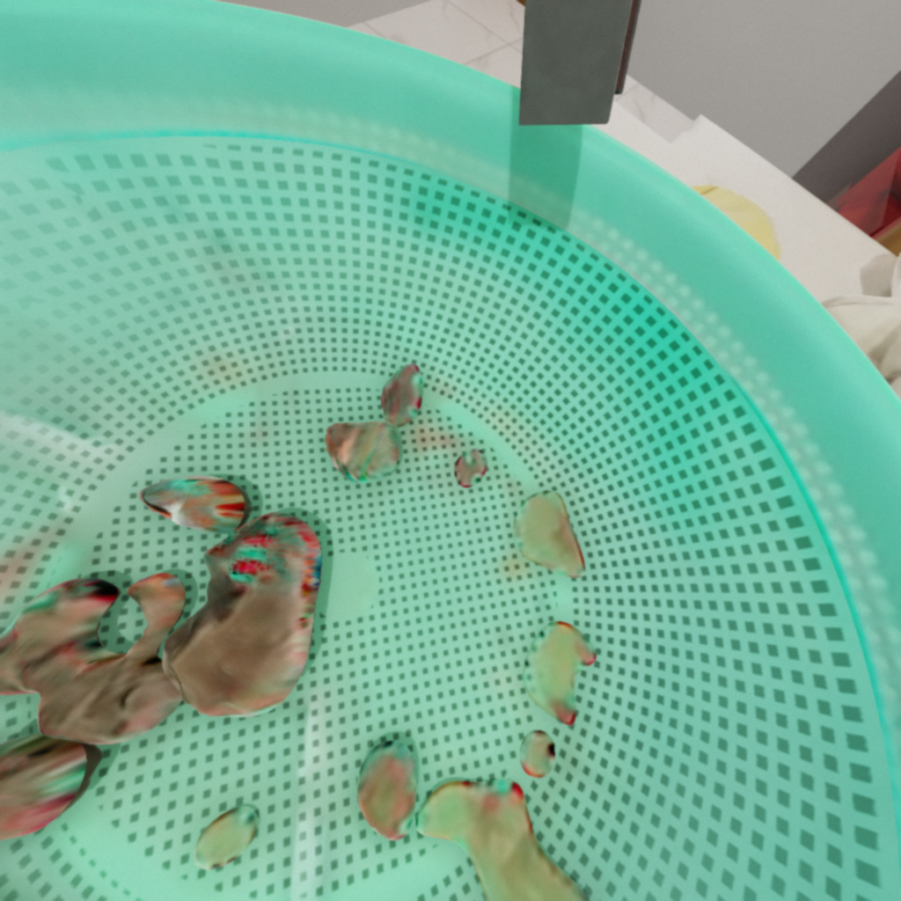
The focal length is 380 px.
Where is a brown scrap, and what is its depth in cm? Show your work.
Position in the image: (225, 658)
Opposite edges: (206, 596), (311, 643)
Size in the image = √((311 - 206)² + (643 - 596)²) = 115 px
Actual size ≈ 3.6 cm
Distance = focal length · actual size / size in the image = 380 · 3.6 / 115 = 11.9 cm
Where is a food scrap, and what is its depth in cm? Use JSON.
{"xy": [202, 493], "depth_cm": 12.7}
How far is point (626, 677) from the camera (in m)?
0.14
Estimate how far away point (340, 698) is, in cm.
13.3
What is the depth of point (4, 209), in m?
0.10
